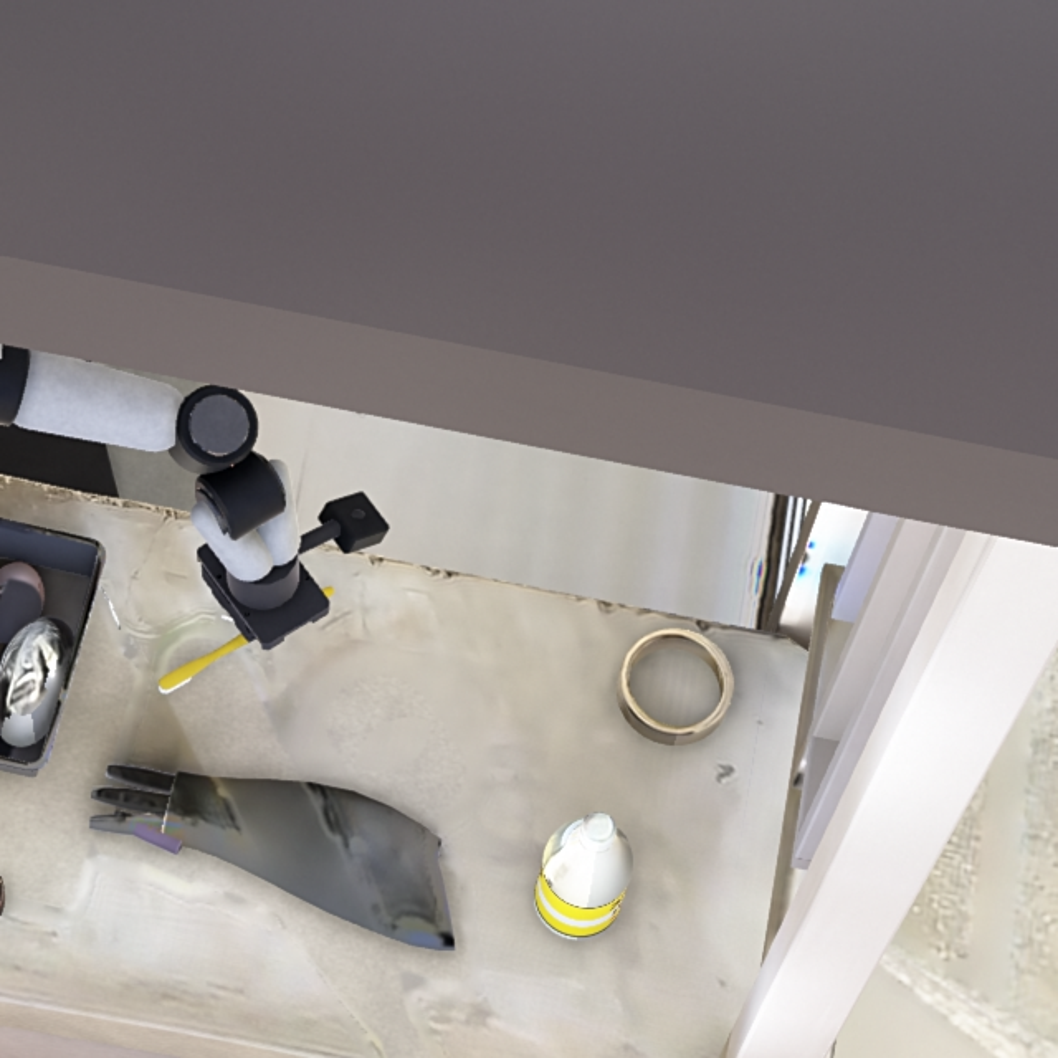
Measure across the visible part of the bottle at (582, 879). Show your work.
Actual size ≈ 6.9 cm
Opposite edges: (540, 868), (626, 891)
Apparent size = √((626 − 540)² + (891 − 868)²) = 89 px
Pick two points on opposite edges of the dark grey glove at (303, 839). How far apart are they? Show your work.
Actual size ≈ 29.2 cm
Opposite edges: (107, 767), (446, 891)
Apparent size = √((446 − 107)² + (891 − 767)²) = 361 px
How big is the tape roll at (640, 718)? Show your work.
Actual size ≈ 9.8 cm
Opposite edges: (656, 741), (693, 631)
Apparent size = √((693 − 656)² + (741 − 631)²) = 116 px
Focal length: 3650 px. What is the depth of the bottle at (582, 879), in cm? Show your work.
Depth = focal length × actual size ÷ apparent size = 3650 × 6.9 ÷ 89 = 283.0 cm
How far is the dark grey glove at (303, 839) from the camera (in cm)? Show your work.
Depth = focal length × actual size ÷ apparent size = 3650 × 29.2 ÷ 361 = 295.2 cm
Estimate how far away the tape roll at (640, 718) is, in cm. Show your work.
Depth = focal length × actual size ÷ apparent size = 3650 × 9.8 ÷ 116 = 308.4 cm
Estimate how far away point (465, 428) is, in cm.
116.2
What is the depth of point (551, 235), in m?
1.129
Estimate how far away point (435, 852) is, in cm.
293.5
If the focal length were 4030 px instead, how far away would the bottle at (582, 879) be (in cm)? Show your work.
Depth = focal length × actual size ÷ apparent size = 4030 × 6.9 ÷ 89 = 312.4 cm
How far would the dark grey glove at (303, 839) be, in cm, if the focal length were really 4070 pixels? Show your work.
Depth = focal length × actual size ÷ apparent size = 4070 × 29.2 ÷ 361 = 329.2 cm
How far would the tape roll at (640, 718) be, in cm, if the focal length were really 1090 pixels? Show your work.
Depth = focal length × actual size ÷ apparent size = 1090 × 9.8 ÷ 116 = 92.1 cm
